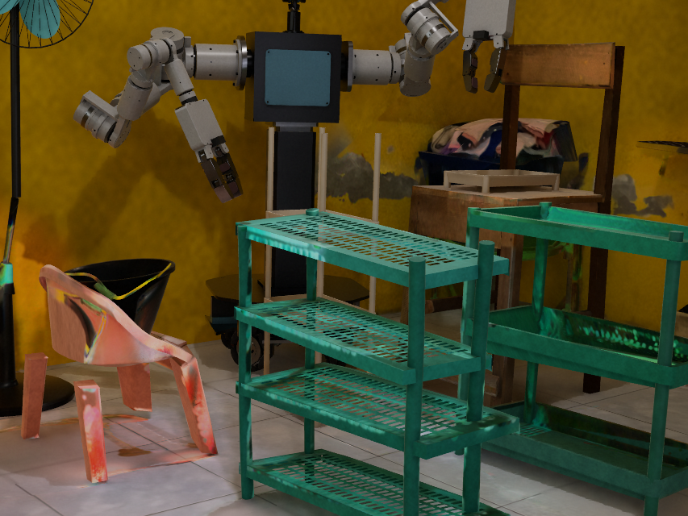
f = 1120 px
is the beige tray at x=473, y=176 nearer to camera compared to the green slotted rack at x=416, y=274
Yes or no? Answer: No
Is distance camera to the pink plastic child chair at x=107, y=333 smaller than 4 meters? Yes or no? Answer: Yes
Is the spot at pixel x=621, y=74 or the spot at pixel x=653, y=255 the nearer one? Answer: The spot at pixel x=653, y=255 is the nearer one.
